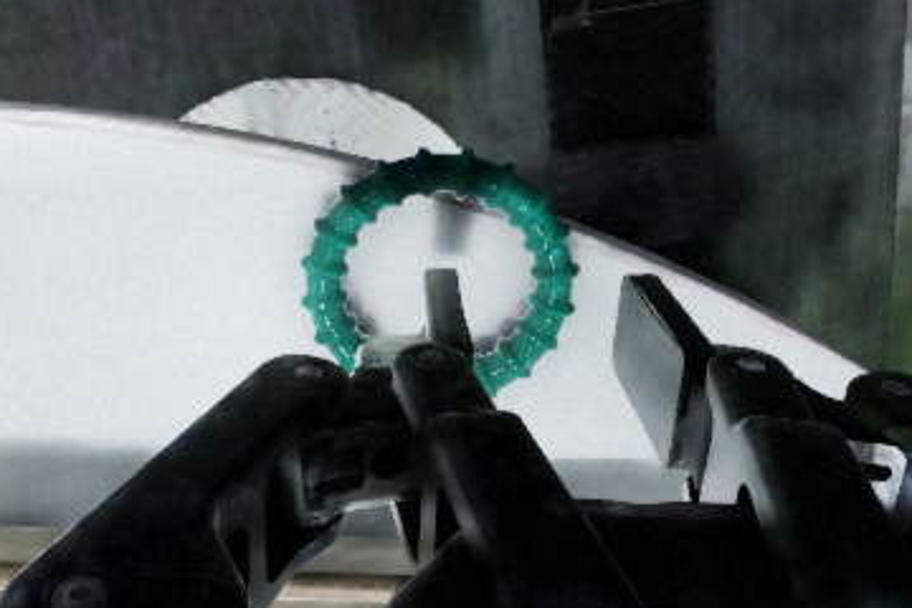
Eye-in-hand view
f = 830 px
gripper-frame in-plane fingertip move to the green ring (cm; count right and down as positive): -2.5, -2.4
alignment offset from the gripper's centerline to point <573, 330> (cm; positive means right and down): +1.6, +1.7
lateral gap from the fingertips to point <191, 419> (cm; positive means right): -7.9
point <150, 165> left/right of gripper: left
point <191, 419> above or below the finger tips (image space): below
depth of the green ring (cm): 17.9
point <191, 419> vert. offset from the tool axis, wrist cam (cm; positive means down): +4.2
